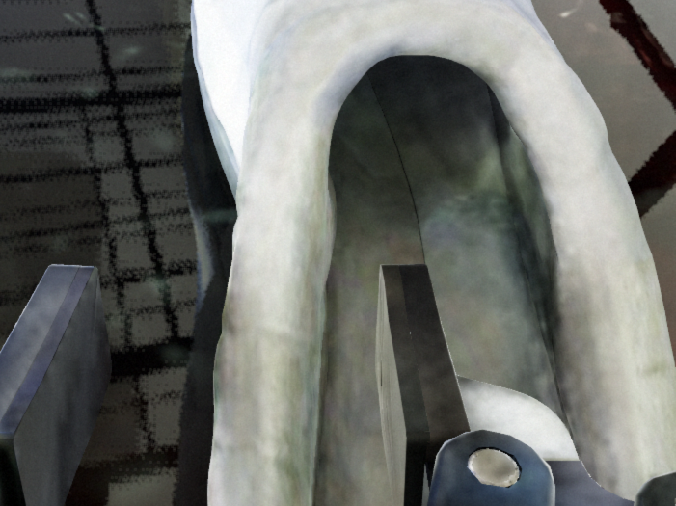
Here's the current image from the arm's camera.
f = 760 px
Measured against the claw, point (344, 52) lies right.
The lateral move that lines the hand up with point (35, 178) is 5.7 centimeters to the left.
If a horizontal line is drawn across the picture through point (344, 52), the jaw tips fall below it.
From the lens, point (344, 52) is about 11.8 centimeters away.
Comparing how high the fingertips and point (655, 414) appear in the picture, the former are higher.
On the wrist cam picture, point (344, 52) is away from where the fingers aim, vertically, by 3.9 centimeters up.
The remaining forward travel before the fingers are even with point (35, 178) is 7.0 centimeters.
